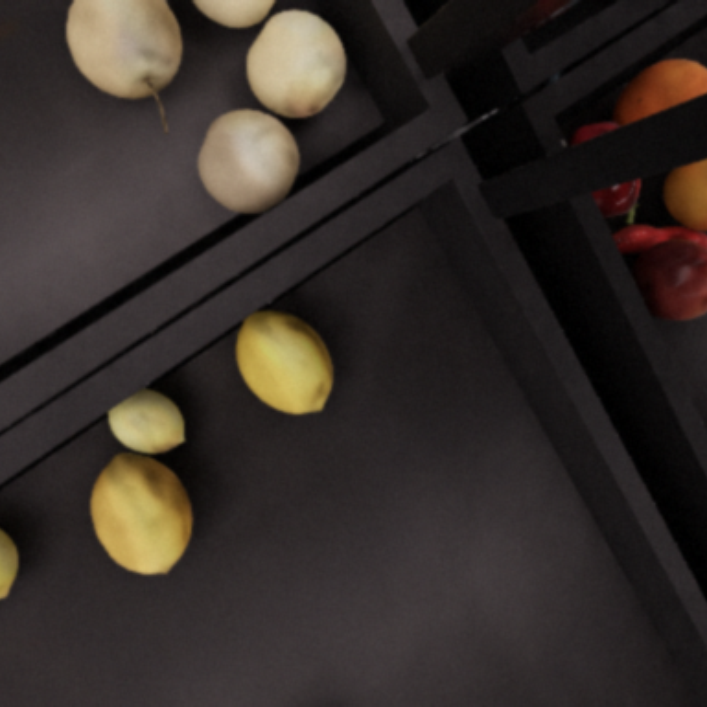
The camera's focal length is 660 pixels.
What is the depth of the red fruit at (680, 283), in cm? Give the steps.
Physical size ≈ 8.1 cm
Opposite edges: (660, 241), (697, 316)
Size in the image = √((697 − 660)² + (316 − 241)²) = 84 px
Depth = focal length × physical size ÷ size in the image = 660 × 8.1 ÷ 84 = 63.6 cm
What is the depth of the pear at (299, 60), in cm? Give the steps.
Physical size ≈ 7.3 cm
Opposite edges: (268, 108), (326, 22)
Size in the image = √((326 − 268)² + (108 − 22)²) = 104 px
Depth = focal length × physical size ÷ size in the image = 660 × 7.3 ÷ 104 = 46.3 cm
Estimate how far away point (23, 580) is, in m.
0.474
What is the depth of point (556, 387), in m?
0.582
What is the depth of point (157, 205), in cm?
50.0
